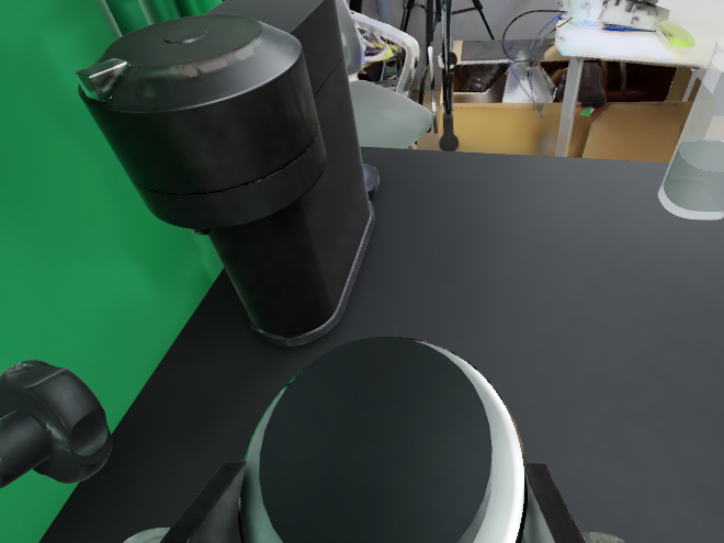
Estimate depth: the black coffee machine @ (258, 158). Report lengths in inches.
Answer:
Looks like 12.2 inches.
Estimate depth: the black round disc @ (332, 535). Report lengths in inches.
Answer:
Looks like 4.3 inches.
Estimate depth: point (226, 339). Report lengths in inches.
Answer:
Looks like 20.8 inches.
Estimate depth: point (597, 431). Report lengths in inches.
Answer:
Looks like 15.3 inches.
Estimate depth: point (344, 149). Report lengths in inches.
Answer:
Looks like 19.4 inches.
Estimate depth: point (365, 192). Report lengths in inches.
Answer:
Looks like 23.2 inches.
